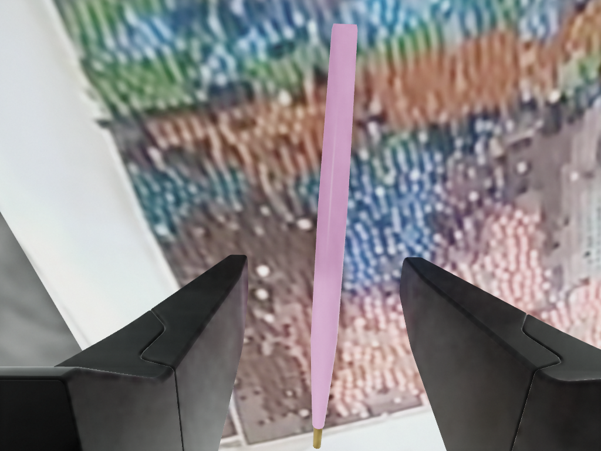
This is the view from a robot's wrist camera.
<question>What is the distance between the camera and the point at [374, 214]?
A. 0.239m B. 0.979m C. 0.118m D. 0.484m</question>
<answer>C</answer>
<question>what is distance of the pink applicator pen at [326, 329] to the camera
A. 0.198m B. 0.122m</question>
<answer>B</answer>
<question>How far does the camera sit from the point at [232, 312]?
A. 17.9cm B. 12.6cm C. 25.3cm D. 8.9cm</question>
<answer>D</answer>
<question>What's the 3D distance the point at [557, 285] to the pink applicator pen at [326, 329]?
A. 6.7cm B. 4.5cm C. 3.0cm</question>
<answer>A</answer>
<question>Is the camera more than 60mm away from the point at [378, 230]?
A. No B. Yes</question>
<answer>B</answer>
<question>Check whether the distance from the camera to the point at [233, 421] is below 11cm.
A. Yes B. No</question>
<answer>B</answer>
